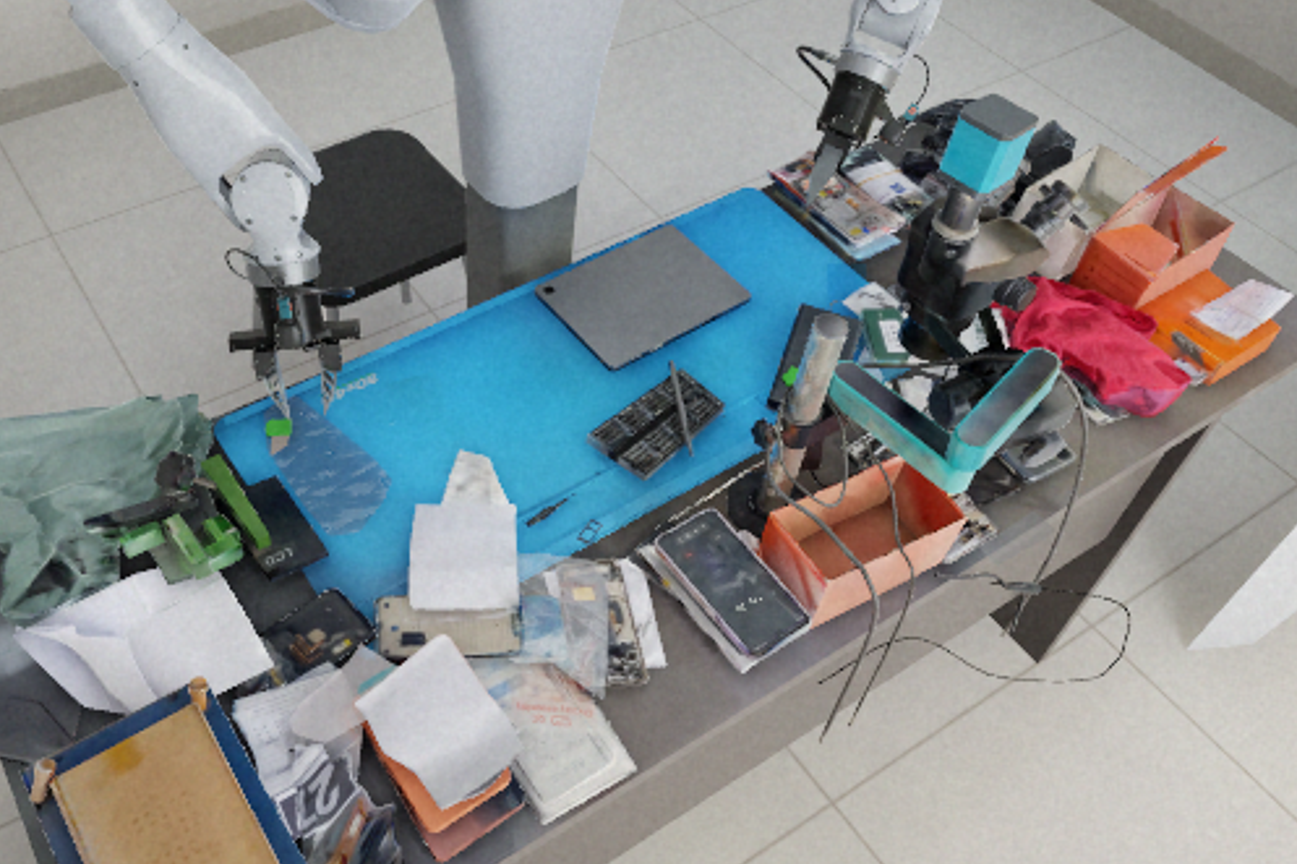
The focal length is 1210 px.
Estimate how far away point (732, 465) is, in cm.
137.7
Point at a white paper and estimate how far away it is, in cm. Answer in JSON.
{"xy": [434, 682], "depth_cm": 113.4}
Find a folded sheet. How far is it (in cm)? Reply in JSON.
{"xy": [100, 651], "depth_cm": 116.6}
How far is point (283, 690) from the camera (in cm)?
115.7
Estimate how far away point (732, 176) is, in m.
2.965
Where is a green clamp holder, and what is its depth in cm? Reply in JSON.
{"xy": [191, 523], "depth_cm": 126.9}
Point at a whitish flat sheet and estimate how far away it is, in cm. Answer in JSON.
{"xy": [471, 489], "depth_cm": 133.6}
